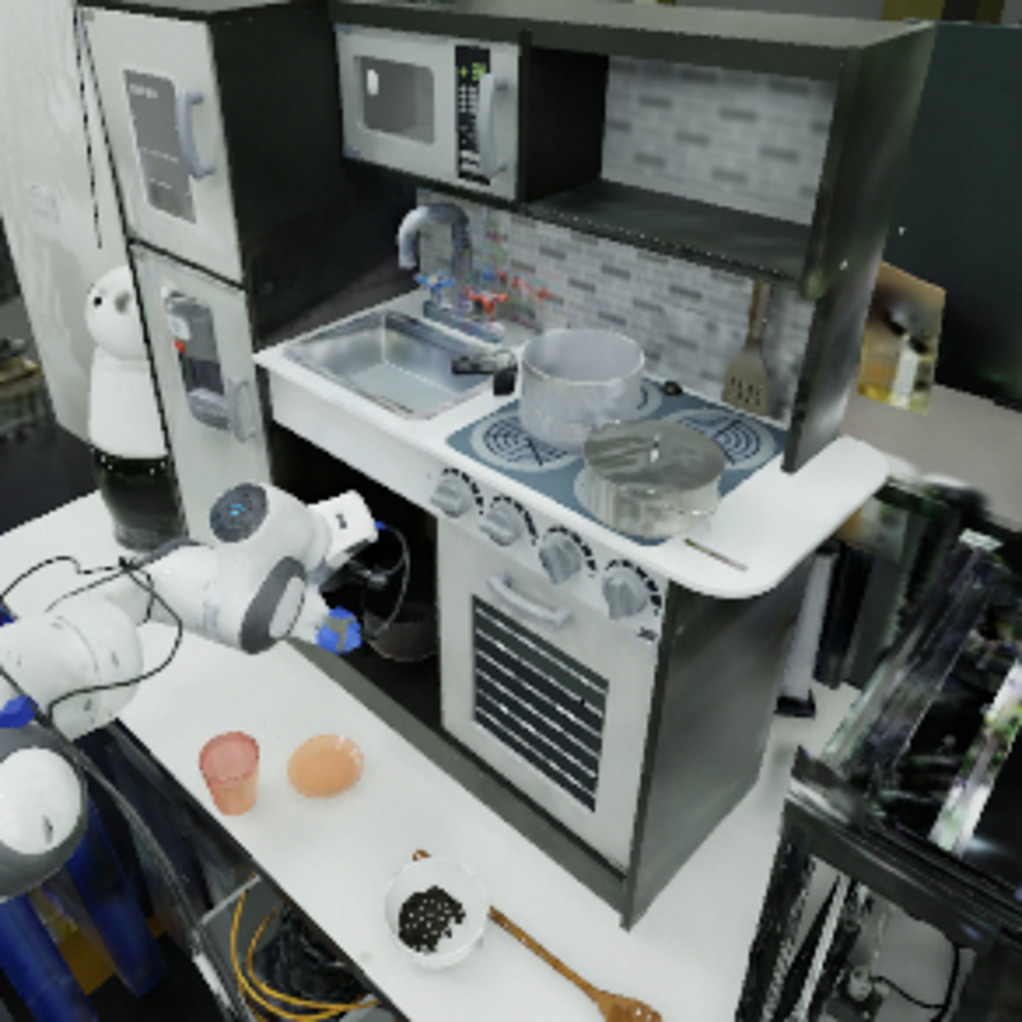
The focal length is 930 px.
(1) From this vantage point, how far off is the white appliance door at [176, 61]? Round it.
Solution: around 102 cm
(2) Could you tell me whether the white bowl would fit into a gap 5 cm wide?
Solution: nope
(3) What's the as-the-crow-flies distance from the white appliance door at [176, 61] to the oven door at [523, 631]? Round it.
Solution: around 72 cm
